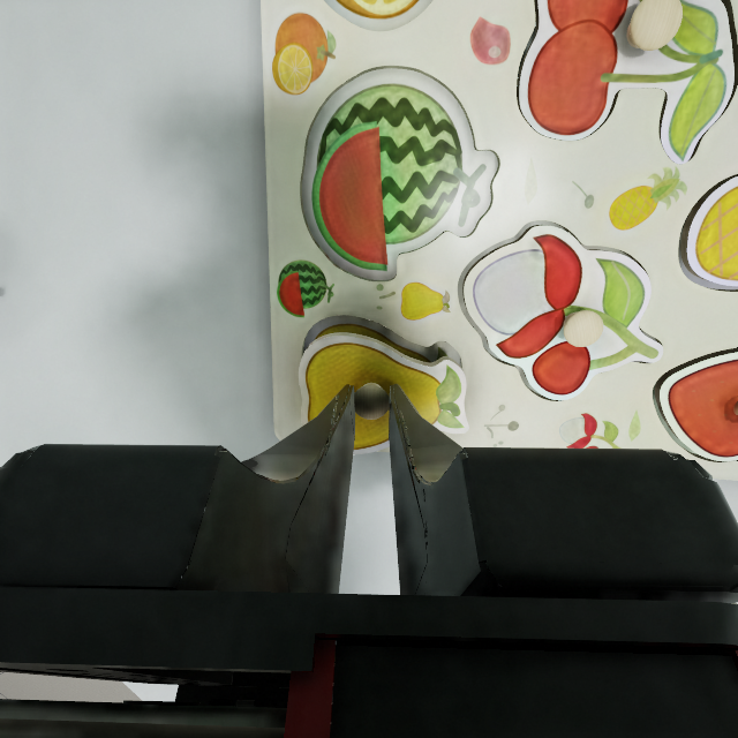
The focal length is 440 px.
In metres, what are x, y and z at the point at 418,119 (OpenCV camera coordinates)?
(0.016, -0.081, 0.141)

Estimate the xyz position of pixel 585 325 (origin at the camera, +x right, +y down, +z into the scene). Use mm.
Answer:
(73, -15, 148)

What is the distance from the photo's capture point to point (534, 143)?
5.46 inches

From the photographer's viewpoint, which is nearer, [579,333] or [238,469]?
[238,469]

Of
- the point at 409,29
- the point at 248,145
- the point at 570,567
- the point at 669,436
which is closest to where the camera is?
the point at 570,567

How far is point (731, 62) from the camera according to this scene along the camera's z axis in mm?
127

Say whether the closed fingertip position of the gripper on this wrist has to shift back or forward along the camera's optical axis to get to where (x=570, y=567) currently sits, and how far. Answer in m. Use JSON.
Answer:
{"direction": "back", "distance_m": 0.116}

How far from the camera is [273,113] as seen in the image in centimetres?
14.0

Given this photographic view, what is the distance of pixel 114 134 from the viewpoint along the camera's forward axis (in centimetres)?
15.1

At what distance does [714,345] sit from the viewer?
6.23 inches

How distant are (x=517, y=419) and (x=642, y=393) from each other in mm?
47

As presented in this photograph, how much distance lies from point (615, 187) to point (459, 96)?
5.8cm

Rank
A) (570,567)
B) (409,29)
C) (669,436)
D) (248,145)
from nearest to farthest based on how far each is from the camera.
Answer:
(570,567), (409,29), (248,145), (669,436)

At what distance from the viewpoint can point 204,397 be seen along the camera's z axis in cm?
18.7

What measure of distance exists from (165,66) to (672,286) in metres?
0.186

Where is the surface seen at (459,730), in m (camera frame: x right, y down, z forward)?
(0.005, 0.022, 0.026)

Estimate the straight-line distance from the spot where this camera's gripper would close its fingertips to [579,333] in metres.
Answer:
0.073

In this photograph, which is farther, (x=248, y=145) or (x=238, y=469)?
(x=248, y=145)

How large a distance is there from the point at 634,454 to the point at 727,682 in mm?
15

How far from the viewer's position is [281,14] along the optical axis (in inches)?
5.13

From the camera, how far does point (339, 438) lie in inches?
4.35

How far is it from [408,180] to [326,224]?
0.032 metres

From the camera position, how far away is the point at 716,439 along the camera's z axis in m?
0.171

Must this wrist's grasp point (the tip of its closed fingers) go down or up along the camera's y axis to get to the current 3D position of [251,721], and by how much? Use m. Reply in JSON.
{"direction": "down", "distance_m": 0.021}

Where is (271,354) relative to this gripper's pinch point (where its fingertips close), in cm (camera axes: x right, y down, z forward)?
(-4.0, -1.0, 3.2)

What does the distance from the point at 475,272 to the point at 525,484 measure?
0.131m

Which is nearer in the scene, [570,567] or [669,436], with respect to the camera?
[570,567]
